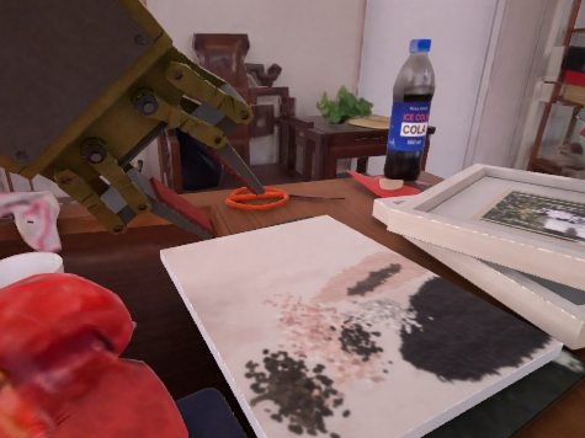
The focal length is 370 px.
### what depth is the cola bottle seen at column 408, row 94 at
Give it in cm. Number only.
61.0

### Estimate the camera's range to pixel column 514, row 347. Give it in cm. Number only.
25.4

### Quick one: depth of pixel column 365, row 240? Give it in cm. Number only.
39.6

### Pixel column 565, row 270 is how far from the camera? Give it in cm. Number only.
30.2

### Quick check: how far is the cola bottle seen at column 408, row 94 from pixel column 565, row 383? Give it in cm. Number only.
47.4

